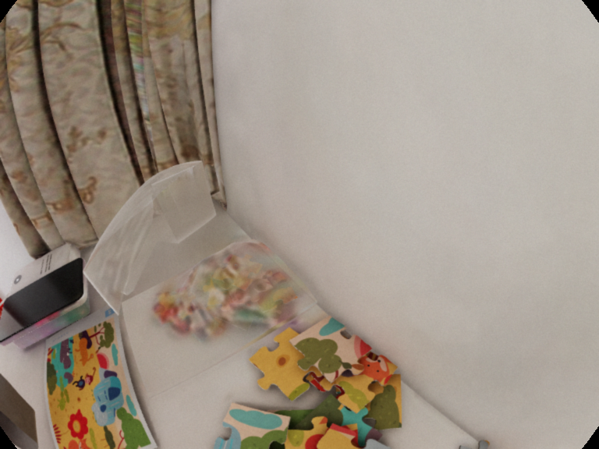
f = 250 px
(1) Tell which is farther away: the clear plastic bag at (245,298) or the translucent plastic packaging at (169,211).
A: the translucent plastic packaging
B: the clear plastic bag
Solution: A
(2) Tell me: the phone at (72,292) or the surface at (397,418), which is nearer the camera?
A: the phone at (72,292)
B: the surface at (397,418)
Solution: B
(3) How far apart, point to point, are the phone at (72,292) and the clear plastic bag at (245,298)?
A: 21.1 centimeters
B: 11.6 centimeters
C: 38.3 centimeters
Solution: A
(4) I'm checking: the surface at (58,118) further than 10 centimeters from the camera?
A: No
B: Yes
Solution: B
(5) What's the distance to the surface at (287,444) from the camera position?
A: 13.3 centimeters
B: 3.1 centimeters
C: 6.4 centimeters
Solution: A
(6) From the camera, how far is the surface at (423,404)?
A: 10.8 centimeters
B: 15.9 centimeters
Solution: B
